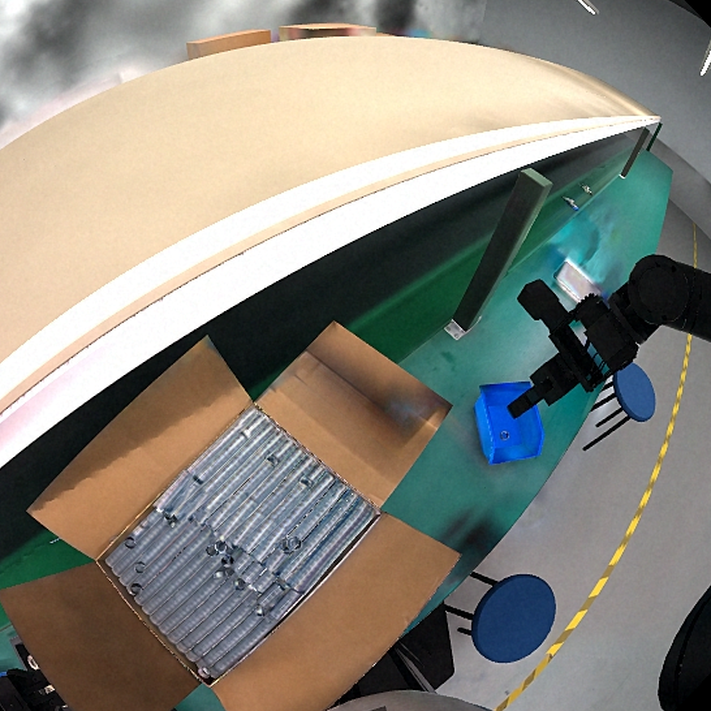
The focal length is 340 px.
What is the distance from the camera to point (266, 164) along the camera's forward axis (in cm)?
25.7

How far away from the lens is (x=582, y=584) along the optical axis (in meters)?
1.064

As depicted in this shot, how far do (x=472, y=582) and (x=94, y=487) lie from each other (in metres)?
1.319

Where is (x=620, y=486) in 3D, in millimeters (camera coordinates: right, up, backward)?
(1377, -673, -1305)

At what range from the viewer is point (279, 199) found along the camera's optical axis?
8.92 inches

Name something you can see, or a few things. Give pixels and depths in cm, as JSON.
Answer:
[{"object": "open cardboard box", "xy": [188, 444], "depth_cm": 41.7}, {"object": "stool", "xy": [528, 602], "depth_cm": 70.4}]

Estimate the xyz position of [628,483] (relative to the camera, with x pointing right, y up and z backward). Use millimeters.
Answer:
(1447, -673, -1312)

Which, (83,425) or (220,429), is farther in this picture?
(83,425)

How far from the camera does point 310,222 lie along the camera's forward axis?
239mm

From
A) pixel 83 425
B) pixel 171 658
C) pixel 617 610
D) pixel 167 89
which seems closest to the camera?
pixel 171 658

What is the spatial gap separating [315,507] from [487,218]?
3.288 ft

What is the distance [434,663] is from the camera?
71.2cm

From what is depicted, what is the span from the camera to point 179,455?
409mm

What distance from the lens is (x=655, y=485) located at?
130.6cm

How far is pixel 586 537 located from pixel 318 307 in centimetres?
156.1

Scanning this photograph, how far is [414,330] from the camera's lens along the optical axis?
748 millimetres

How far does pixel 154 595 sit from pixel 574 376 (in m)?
0.655

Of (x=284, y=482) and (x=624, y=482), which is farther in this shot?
(x=624, y=482)
